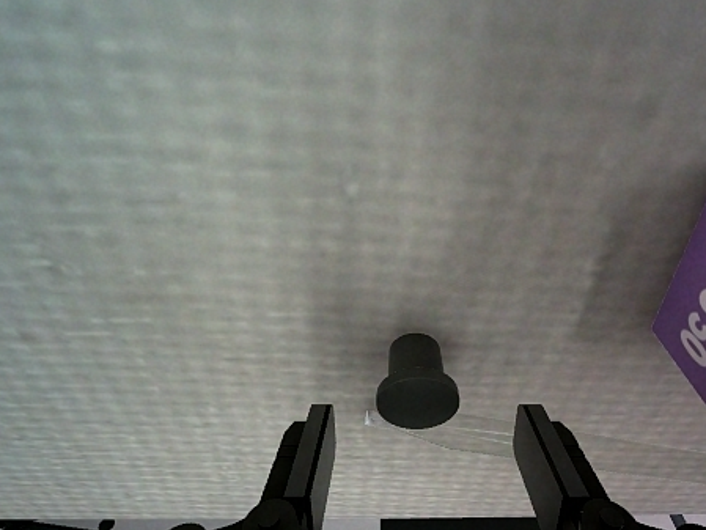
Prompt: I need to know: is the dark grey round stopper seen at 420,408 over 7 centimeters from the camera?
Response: yes

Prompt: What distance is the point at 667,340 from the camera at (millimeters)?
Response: 140 millimeters

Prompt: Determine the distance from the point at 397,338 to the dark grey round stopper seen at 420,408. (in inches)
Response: 1.1 inches

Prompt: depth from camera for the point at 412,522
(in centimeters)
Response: 30.9 centimeters

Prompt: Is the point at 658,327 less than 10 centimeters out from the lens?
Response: no

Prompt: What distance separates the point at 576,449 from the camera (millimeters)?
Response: 113 millimeters

